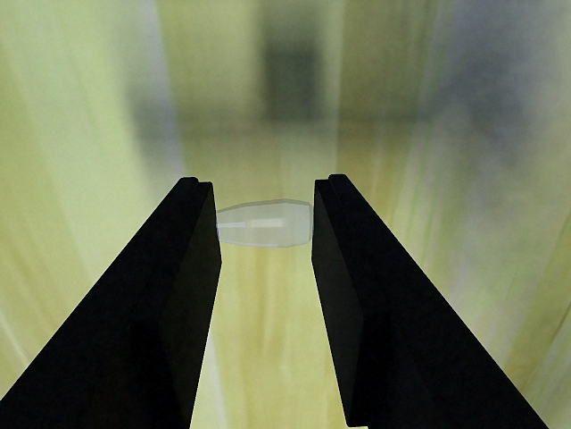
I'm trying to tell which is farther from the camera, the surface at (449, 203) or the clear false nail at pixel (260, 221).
The surface at (449, 203).
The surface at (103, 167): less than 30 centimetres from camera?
Yes.
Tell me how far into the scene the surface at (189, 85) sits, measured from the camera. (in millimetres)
Around 150 millimetres.
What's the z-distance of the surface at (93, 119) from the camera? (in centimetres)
Around 16 centimetres.
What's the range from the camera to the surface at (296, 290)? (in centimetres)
Around 21 centimetres.
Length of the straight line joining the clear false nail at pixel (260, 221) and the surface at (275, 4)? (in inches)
Around 4 inches.
